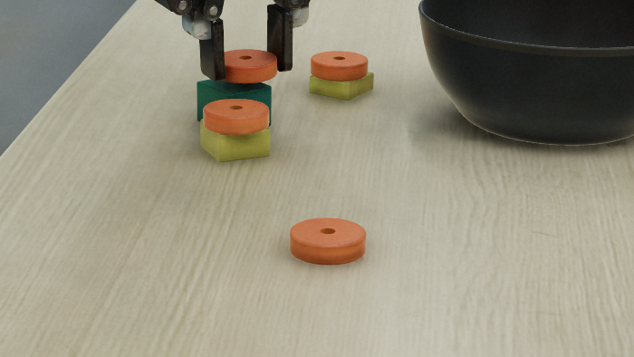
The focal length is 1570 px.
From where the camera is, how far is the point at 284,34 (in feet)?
3.01

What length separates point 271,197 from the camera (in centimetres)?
82.4

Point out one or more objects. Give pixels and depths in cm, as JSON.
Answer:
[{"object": "olive green block", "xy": [332, 88], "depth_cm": 99.0}, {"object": "orange disc", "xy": [261, 67], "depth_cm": 90.9}, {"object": "black bowl", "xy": [550, 61], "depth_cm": 86.3}]

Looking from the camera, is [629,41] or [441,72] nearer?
[441,72]

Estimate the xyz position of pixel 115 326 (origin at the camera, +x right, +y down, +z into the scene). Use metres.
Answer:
(-0.086, 0.064, 0.673)

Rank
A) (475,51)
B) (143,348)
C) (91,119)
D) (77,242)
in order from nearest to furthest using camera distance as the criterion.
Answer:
1. (143,348)
2. (77,242)
3. (475,51)
4. (91,119)

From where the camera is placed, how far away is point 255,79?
910 mm

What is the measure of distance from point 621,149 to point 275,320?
1.007 ft

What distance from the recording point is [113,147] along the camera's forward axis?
0.90m

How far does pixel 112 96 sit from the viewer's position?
987 mm

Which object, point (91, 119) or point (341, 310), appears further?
point (91, 119)

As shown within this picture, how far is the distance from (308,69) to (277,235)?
0.973 ft

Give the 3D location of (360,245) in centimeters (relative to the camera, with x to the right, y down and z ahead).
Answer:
(2.1, 3.2, 74.5)

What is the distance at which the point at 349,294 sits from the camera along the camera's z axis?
71.0cm

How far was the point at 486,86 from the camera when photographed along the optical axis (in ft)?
2.92

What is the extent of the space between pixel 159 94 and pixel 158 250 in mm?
256

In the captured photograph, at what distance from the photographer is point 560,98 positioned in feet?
2.87

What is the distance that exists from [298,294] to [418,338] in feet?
0.22
